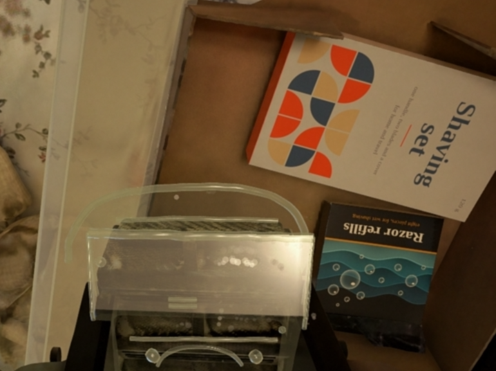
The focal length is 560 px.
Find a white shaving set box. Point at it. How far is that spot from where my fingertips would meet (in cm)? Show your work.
Where the fingertips would meet: pixel (197, 314), depth: about 13.7 cm
White shaving set box: pixel (320, 129), depth: about 43.2 cm
Ahead = object depth - fingertip depth = 43.2 - 13.7 = 29.5 cm
Right of the fingertips: about 11.1 cm
Down from the fingertips: about -9.8 cm
Total distance = sqrt(ahead^2 + right^2 + down^2) = sqrt(29.5^2 + 11.1^2 + (-9.8)^2) = 33.0 cm
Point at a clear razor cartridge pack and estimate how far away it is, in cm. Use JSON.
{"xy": [197, 344], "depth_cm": 12.2}
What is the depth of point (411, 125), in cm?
42.6
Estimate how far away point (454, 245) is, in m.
0.501
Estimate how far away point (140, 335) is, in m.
0.123
